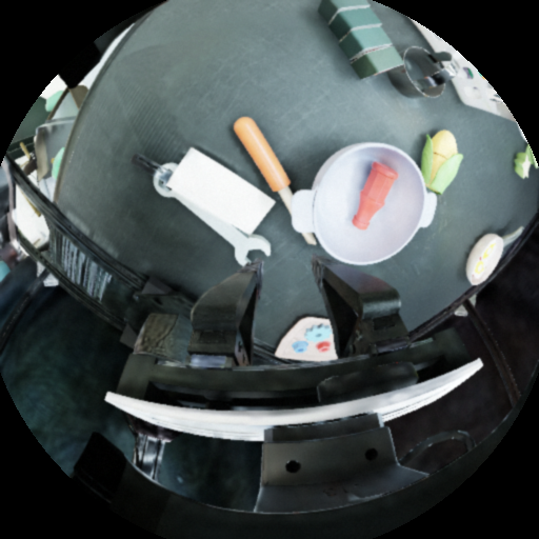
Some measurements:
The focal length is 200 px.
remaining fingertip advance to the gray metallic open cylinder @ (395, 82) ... 3 in.
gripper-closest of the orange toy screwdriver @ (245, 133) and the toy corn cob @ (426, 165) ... The orange toy screwdriver.
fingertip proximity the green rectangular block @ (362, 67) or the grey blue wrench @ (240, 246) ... The grey blue wrench.
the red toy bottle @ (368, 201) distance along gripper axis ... 2 in.
